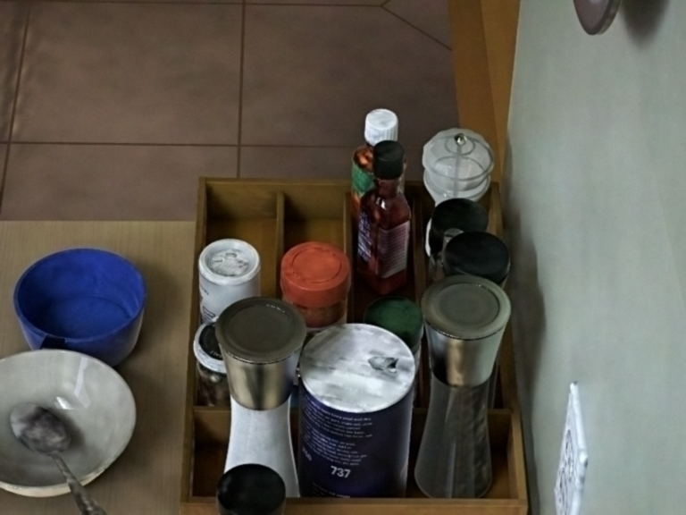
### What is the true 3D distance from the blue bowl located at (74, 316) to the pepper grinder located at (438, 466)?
1.2 feet

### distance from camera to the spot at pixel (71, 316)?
5.8 feet

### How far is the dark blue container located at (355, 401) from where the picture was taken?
5.0 feet

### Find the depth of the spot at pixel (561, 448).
4.7 feet

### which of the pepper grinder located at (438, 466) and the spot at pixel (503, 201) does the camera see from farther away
The spot at pixel (503, 201)

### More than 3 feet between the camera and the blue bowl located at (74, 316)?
Yes

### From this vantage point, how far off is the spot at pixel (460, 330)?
4.9 feet

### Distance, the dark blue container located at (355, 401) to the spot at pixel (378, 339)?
0.2 feet

